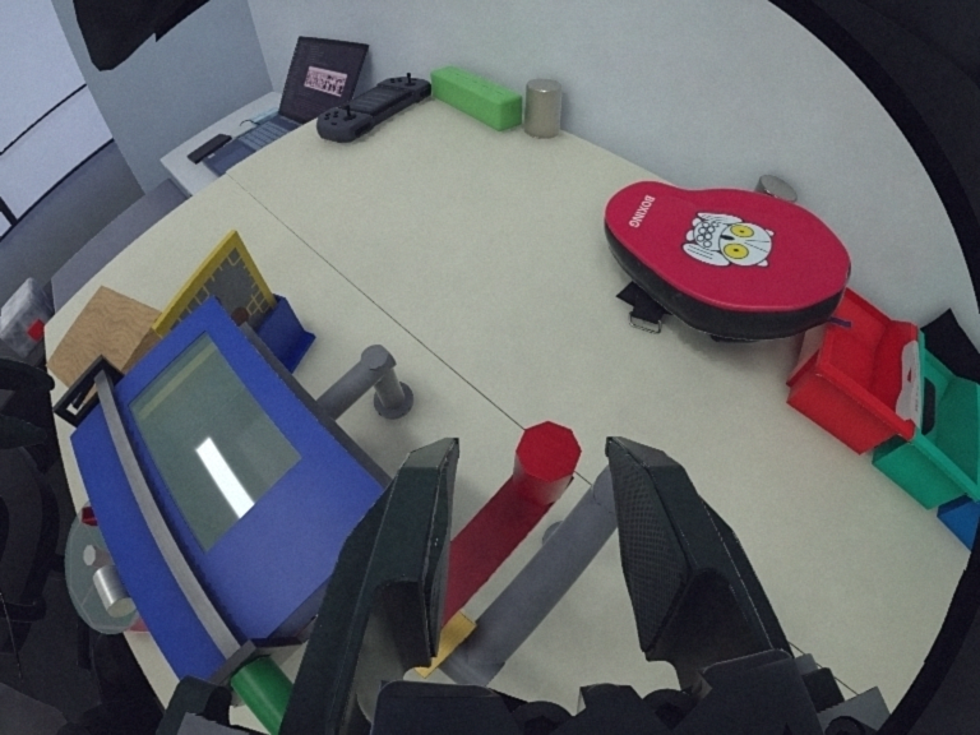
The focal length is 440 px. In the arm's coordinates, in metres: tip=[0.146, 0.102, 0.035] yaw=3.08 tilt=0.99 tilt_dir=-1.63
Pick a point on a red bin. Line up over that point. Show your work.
Red bin: at (846, 380)
Going straight down, the gripper lands at: (529, 462)
Gap right in the image ≈ 0.277 m
Gap up in the image ≈ 0.099 m
Image right, in the arm's axes = (cos(yaw), sin(yaw)) = (cos(3.08), sin(3.08)) = (-0.998, 0.062)
Image up, in the arm's axes = (-sin(yaw), cos(yaw)) = (-0.062, -0.998)
Move = gap right × image right + gap up × image up = 0.277 × (-0.998, 0.062) + 0.099 × (-0.062, -0.998) = (-0.283, -0.082) m
Target = tip + move = (0.146, 0.102) + (-0.283, -0.082) = (-0.137, 0.020) m
Distance to move = √((-0.283)² + (-0.082)²) = 0.295 m
Lined up to begin with (within 0.02 m)? 0.295 ≥ 0.02, so no
